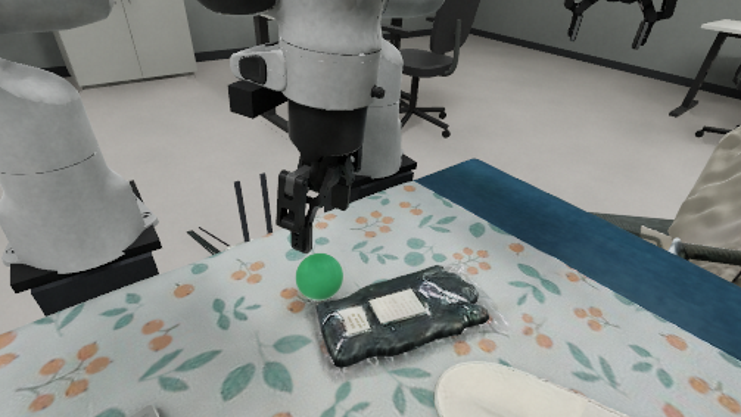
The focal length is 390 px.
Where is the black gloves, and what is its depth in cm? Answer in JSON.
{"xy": [338, 335], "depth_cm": 45.0}
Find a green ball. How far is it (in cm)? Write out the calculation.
Location: (326, 285)
Edge pixels: (296, 277), (343, 277)
Apparent size = 343 - 296 = 47 px
Actual size ≈ 5.8 cm
Distance from the camera = focal length · actual size / apparent size = 390 · 5.8 / 47 = 48.1 cm
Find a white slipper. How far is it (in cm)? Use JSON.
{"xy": [467, 401], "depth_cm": 40.6}
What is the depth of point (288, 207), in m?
0.363
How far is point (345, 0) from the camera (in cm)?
28.5
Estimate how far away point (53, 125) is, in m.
0.442
